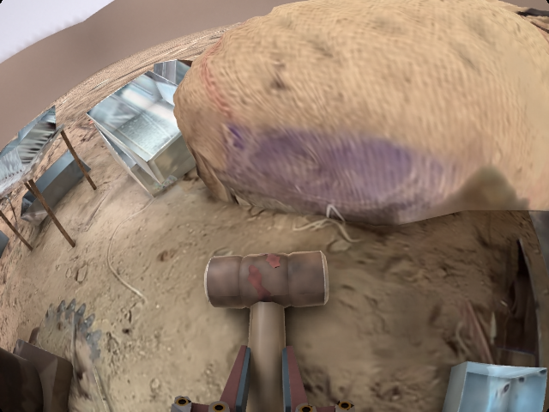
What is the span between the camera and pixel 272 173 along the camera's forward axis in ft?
0.722

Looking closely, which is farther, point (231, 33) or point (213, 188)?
point (213, 188)

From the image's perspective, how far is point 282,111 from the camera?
14.3 cm

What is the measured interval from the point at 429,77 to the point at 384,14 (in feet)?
0.137

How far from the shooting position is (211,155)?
21.2cm

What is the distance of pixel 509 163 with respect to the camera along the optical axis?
10.1cm

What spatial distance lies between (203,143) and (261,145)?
0.054m

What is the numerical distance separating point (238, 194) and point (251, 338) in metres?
0.154

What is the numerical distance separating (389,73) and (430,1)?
67 mm

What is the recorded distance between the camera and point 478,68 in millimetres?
71

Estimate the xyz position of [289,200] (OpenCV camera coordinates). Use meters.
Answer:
(0.015, -0.006, 0.241)

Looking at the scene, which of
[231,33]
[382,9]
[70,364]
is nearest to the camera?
[382,9]

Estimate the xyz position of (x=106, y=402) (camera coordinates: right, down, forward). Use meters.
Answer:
(-0.160, 0.188, 0.126)

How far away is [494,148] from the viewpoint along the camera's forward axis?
93 millimetres

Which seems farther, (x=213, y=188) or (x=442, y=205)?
(x=213, y=188)

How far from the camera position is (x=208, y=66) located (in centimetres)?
12.9

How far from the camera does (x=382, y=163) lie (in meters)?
0.145
